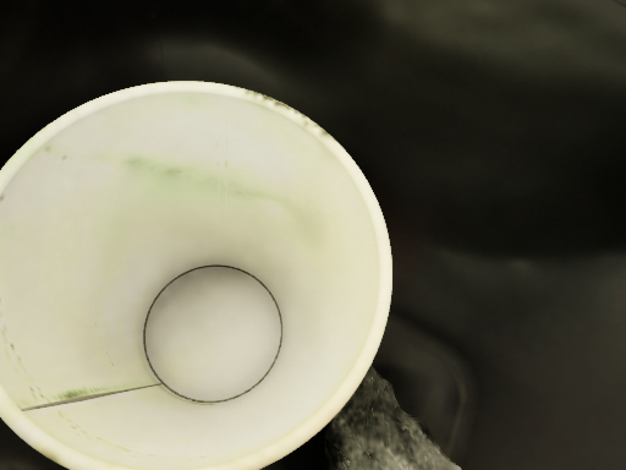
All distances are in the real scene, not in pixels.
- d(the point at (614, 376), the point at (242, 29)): 15.0 cm
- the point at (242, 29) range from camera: 12.7 cm
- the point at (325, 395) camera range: 9.7 cm
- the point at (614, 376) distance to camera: 14.2 cm
